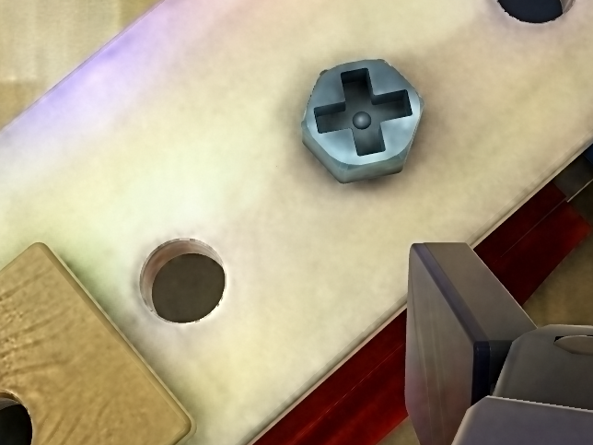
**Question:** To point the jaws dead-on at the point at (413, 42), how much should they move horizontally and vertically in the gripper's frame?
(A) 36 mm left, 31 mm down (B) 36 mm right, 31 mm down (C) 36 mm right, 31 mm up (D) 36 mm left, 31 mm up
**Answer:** (C) 36 mm right, 31 mm up

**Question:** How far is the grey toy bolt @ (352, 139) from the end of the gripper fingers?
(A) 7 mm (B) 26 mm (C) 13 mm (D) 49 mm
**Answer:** (D) 49 mm

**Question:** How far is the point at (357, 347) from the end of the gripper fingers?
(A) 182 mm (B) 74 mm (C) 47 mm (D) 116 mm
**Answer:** (C) 47 mm

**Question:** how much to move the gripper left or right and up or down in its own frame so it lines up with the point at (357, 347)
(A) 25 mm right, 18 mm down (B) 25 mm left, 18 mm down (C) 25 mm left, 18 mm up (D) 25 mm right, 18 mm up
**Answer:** (A) 25 mm right, 18 mm down

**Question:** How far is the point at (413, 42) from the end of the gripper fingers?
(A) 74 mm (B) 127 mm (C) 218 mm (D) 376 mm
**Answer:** (A) 74 mm

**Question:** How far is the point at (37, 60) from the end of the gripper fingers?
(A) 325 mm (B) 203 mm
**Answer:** (B) 203 mm

